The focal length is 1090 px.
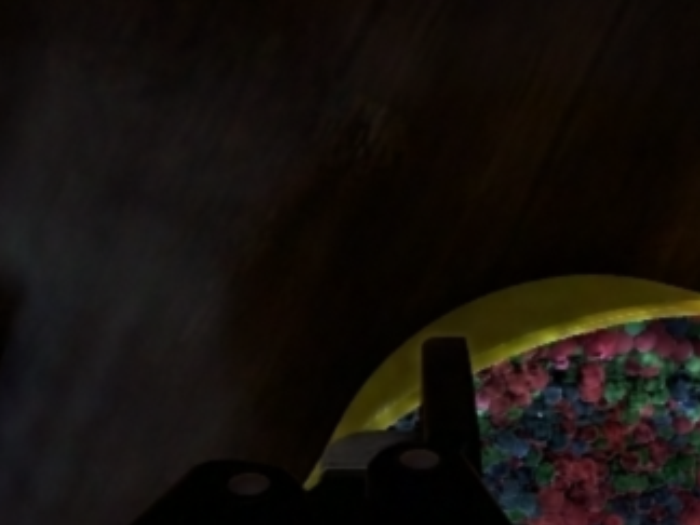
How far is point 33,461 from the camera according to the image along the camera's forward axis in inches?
10.91

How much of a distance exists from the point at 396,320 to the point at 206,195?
5.7 centimetres

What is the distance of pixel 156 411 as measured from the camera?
27.5 cm

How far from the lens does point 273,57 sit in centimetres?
23.5

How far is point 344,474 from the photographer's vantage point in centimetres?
12.8

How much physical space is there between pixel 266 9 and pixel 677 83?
9.6 centimetres

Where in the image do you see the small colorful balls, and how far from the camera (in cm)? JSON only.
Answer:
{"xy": [653, 351], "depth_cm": 23.9}

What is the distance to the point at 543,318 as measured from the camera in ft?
0.693

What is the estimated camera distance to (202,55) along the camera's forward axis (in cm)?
23.3

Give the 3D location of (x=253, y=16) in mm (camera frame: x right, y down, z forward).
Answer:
(-20, -52, 230)

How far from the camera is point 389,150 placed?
249mm

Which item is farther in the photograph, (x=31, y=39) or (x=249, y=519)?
(x=31, y=39)

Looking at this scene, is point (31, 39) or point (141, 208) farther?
point (141, 208)

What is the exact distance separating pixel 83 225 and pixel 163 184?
0.020m

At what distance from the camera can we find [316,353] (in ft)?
0.894

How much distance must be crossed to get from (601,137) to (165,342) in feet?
0.377

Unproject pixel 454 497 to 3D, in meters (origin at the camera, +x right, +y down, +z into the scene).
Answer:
(0.011, 0.024, 0.112)
